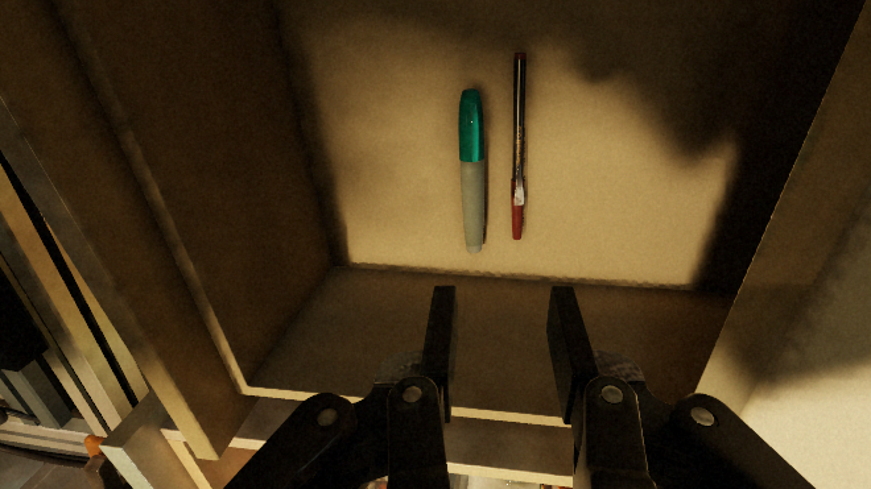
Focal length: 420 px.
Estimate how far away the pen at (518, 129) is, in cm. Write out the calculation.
Actual span: about 14.8 cm
Endpoints: (516, 239), (520, 51)
Span in pixels = sqrt((520 - 516)^2 + (239 - 51)^2) = 188 px
Distance from the camera = focal length * actual span / span in pixels = 420 * 14.8 / 188 = 33.1 cm
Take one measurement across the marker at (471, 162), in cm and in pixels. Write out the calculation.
Actual span: about 13.6 cm
Endpoints: (471, 88), (471, 252)
Span in pixels = 252 - 88 = 164 px
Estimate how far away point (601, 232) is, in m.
0.362
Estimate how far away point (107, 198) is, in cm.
19.5
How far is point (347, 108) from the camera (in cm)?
32.8
